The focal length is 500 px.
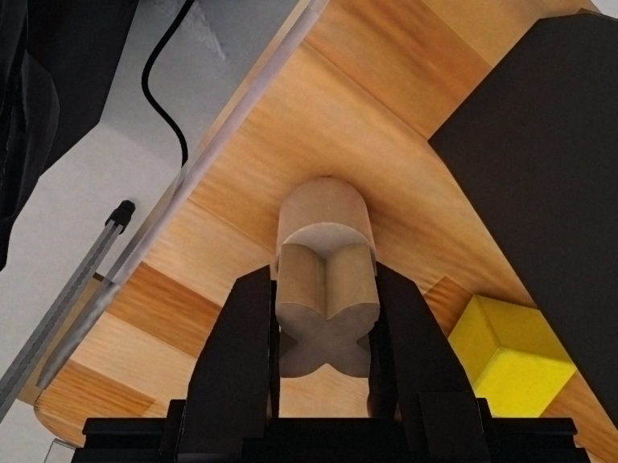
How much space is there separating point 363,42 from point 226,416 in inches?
4.00

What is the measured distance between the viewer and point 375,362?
0.113 meters

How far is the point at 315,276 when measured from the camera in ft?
0.412

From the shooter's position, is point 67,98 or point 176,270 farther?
point 67,98

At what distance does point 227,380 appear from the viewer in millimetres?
99

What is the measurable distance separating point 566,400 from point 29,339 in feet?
1.559

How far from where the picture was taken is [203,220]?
0.165m

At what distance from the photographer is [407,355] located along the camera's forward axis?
4.16 inches

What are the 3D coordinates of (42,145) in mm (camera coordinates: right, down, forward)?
(-216, -69, 403)

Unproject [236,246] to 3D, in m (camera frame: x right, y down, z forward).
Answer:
(-0.025, 0.005, 0.171)

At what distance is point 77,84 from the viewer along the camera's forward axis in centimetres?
53.3

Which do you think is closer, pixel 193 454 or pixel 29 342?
pixel 193 454

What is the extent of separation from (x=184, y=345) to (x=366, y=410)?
82 millimetres

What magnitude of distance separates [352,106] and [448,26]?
0.109 feet

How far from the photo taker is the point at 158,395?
0.684 ft

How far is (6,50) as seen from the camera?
10.42 inches

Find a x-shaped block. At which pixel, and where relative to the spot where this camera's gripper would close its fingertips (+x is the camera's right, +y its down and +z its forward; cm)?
[333,290], offset (0.2, -0.4, -1.3)

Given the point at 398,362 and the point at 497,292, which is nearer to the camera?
the point at 398,362
